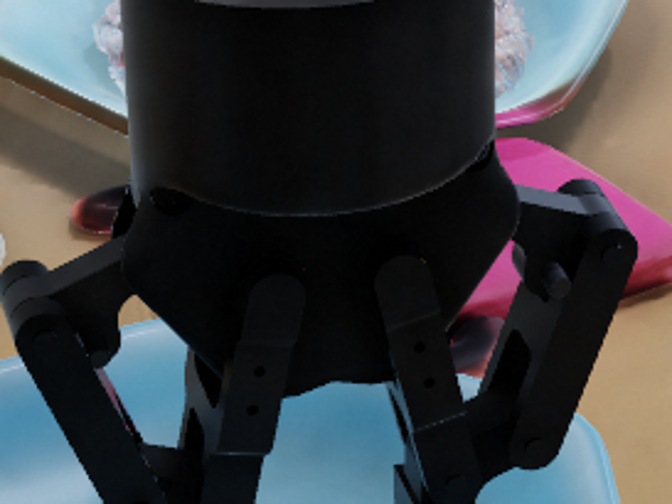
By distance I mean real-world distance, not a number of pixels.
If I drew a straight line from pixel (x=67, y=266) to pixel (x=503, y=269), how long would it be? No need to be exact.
Approximately 10 inches.
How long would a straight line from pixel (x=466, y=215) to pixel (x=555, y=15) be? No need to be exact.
Approximately 15 inches.
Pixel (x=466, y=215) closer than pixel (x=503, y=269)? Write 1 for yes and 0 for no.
1
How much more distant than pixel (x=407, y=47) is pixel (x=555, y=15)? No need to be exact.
Approximately 17 inches.
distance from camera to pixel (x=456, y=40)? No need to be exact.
Approximately 26 inches.
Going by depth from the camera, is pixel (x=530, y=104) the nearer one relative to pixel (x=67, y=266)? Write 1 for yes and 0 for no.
0
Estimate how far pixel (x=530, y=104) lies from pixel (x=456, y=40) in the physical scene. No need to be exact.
Approximately 13 inches.
